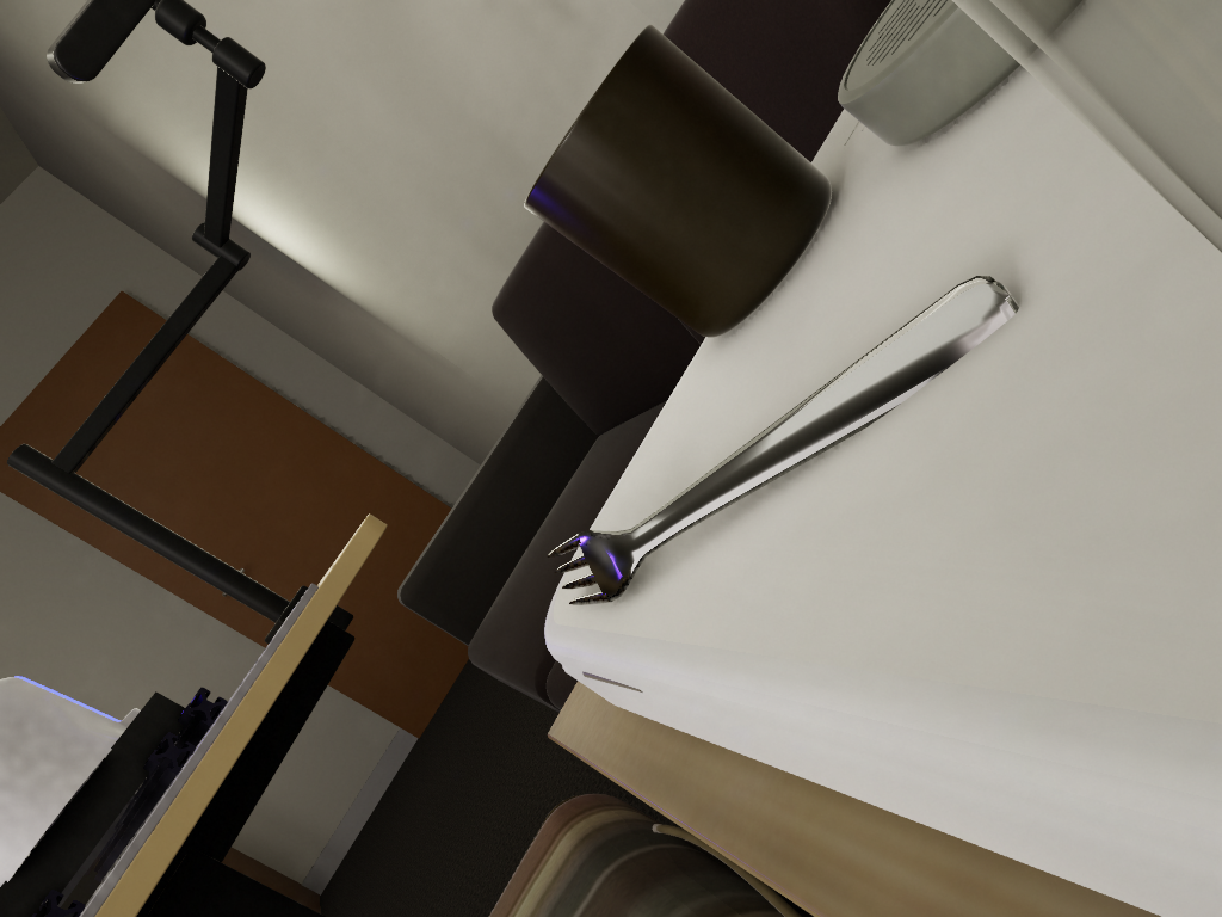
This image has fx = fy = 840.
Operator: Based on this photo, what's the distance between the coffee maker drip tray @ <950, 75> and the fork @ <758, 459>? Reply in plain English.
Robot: Roughly 139 mm in a straight line.
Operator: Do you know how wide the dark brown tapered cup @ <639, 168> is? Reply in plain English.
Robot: 99 mm
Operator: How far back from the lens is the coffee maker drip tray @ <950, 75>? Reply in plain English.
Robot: About 256 mm.
